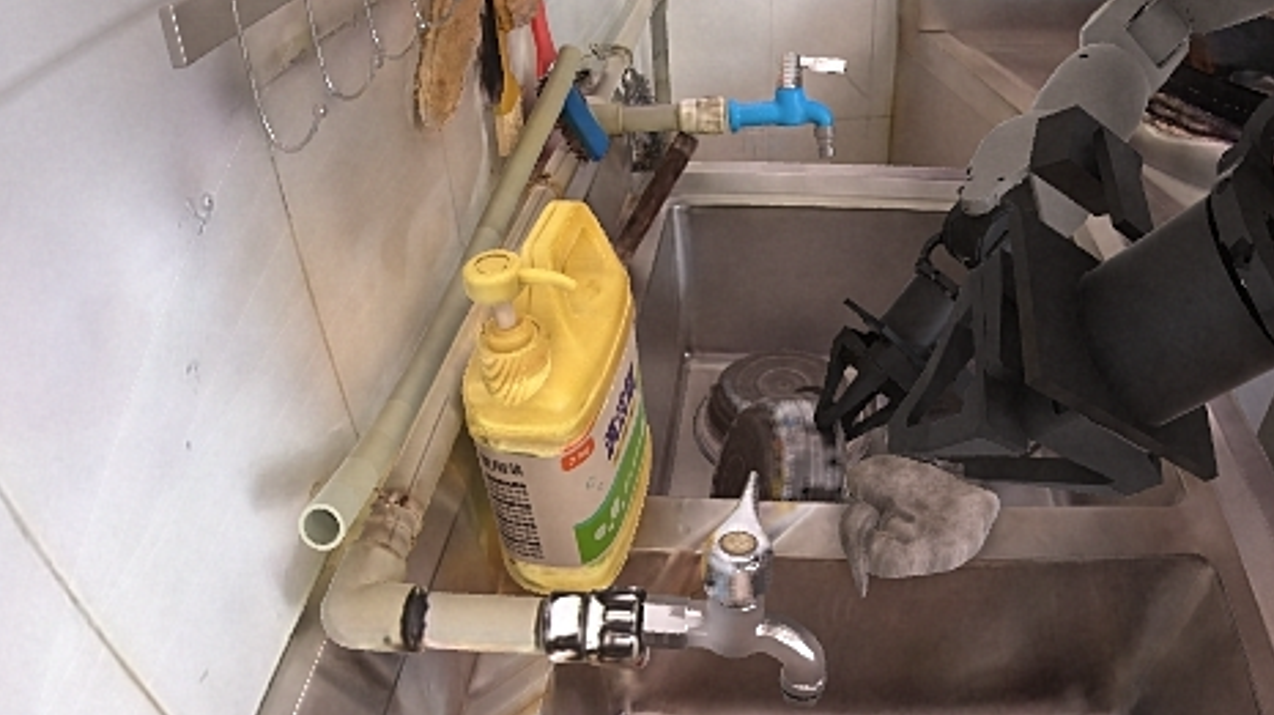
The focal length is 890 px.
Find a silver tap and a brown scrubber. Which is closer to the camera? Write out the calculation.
Silver tap: at (702, 617), depth: about 35.3 cm
Brown scrubber: at (453, 58), depth: about 50.9 cm
Depths: 35.3 < 50.9
Closer to the camera: silver tap
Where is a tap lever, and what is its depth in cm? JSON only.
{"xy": [738, 557], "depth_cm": 33.3}
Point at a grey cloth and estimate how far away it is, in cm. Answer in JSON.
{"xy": [913, 516], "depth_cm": 56.9}
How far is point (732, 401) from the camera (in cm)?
96.6
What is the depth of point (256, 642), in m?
0.356
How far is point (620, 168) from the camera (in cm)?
96.5
